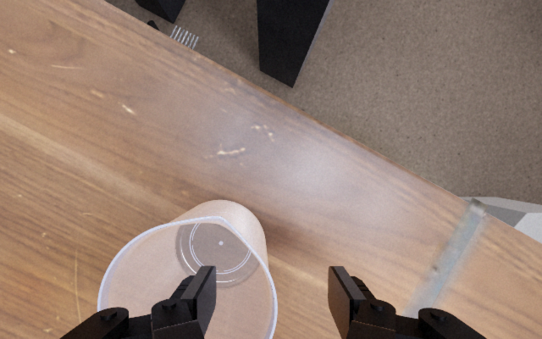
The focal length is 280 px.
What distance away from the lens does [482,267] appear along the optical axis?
0.224 metres

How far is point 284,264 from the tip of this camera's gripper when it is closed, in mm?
78

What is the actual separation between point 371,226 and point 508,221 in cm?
86.5

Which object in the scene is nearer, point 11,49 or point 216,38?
point 11,49

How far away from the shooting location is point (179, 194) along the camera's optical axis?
0.215m

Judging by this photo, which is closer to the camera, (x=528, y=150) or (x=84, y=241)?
(x=84, y=241)

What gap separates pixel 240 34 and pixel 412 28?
0.653 m

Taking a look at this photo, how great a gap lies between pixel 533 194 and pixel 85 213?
1.488m

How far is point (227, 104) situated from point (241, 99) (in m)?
0.011

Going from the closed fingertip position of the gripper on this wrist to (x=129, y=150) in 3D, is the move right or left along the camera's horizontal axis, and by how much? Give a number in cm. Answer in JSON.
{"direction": "left", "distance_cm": 10.7}

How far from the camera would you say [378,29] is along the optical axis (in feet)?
3.532

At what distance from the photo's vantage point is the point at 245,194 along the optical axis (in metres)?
0.217

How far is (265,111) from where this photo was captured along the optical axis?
0.214m

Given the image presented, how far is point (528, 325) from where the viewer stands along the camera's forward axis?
0.227 meters

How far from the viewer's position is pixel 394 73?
1.086 m

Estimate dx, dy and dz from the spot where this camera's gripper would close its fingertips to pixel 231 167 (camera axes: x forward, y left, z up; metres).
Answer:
(0.072, 0.031, 0.061)

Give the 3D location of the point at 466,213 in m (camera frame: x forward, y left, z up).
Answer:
(0.222, -0.152, -0.035)

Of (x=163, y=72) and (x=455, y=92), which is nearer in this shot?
(x=163, y=72)

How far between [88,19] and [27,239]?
17.0 cm

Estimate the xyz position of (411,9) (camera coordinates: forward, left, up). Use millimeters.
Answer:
(1077, -531, 605)

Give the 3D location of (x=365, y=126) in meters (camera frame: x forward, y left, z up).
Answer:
(1.092, -0.363, 0.164)

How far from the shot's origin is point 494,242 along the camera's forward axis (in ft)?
0.733

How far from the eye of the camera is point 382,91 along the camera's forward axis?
3.567 ft

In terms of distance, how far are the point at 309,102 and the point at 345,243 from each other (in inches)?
36.23

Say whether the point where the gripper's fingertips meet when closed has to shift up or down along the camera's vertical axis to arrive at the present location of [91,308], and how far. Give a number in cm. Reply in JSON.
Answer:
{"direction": "down", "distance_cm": 4.8}
